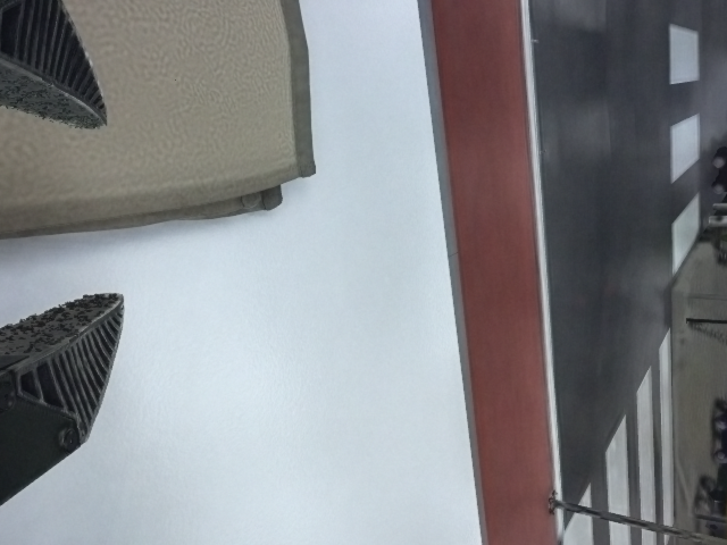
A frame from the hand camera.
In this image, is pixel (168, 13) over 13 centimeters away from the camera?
yes
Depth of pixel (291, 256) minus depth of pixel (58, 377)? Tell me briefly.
By about 22.8 centimeters.
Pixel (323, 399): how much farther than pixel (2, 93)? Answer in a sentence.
It's 25.0 centimeters farther away.
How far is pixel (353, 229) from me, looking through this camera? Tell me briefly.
Looks like 42.2 centimeters.
